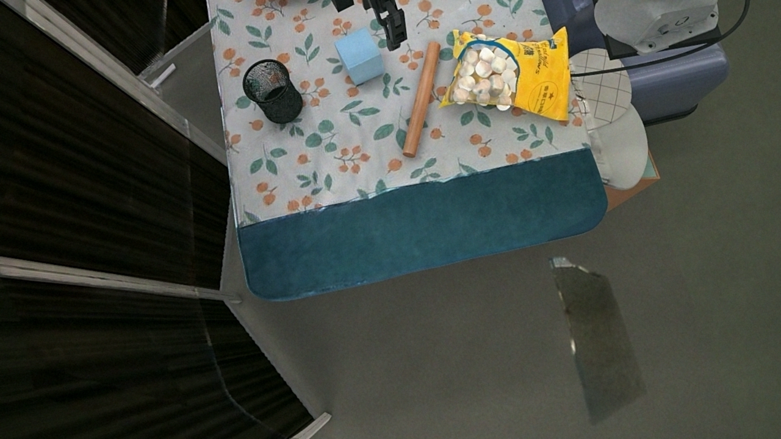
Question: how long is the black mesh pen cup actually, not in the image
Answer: 0.128 m

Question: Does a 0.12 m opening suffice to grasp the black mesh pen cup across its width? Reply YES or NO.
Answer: YES

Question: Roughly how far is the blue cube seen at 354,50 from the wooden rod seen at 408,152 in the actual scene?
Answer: 0.223 m

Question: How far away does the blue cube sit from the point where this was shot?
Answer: 0.841 m

